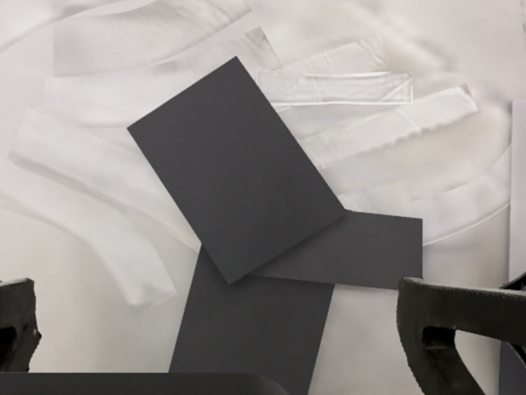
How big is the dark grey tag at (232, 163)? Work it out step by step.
Physical size ≈ 9.8 cm
Opposite edges: (184, 90), (288, 248)
Apparent size = √((288 - 184)² + (248 - 90)²) = 189 px
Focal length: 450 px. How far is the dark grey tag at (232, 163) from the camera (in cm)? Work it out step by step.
Distance = focal length · physical size / apparent size = 450 · 9.8 / 189 = 23.3 cm
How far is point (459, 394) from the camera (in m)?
0.086
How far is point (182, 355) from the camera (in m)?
0.226
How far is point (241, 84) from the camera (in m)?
0.234
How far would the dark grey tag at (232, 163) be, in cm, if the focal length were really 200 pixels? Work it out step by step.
Distance = focal length · physical size / apparent size = 200 · 9.8 / 189 = 10.4 cm
